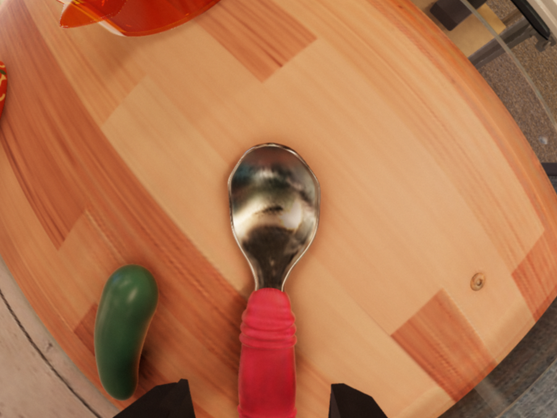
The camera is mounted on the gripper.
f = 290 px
Which way should I jog the tool to line it up with the spot at <482, 316>, left or right? Reply in plain English.

I'd say right.

How far laterally do the gripper fingers have to travel to be aligned with the green cucumber? Reply in plain English.

Close to 6 centimetres left.

In the direction the gripper is pointing, how far off is the spoon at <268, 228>? Reply in plain English.

The spoon: 3 centimetres.

What's the sideways correction so the jaws line up with the spot at <169, 195>? Reply in plain English.

4 centimetres left, approximately.

Is the spot at <211, 44> rightward of where the gripper currently is?

no

Looking at this wrist-camera photo, should the end effector go up or down to be pointed right at the spoon? Reply in plain English.

Up in the wrist-cam view.

